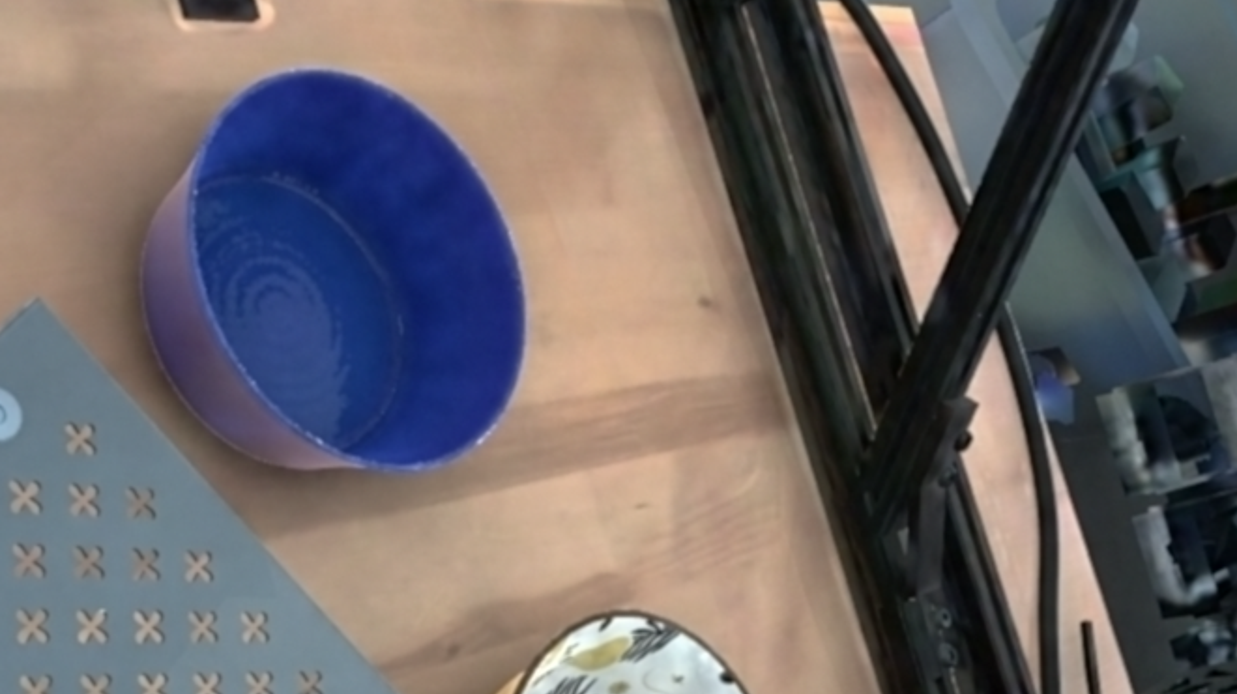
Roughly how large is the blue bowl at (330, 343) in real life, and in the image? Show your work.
Actual size ≈ 11.6 cm
Edges: (140, 270), (520, 270)
Size in the image = 520 − 140 = 380 px
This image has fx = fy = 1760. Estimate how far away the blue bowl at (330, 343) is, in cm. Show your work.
Distance = focal length × actual size / size in the image = 1760 × 11.6 / 380 = 53.7 cm
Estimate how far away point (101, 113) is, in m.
0.50
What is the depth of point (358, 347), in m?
0.54
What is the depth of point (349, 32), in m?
0.58
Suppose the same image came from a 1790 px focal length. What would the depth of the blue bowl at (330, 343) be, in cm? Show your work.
Distance = focal length × actual size / size in the image = 1790 × 11.6 / 380 = 54.6 cm
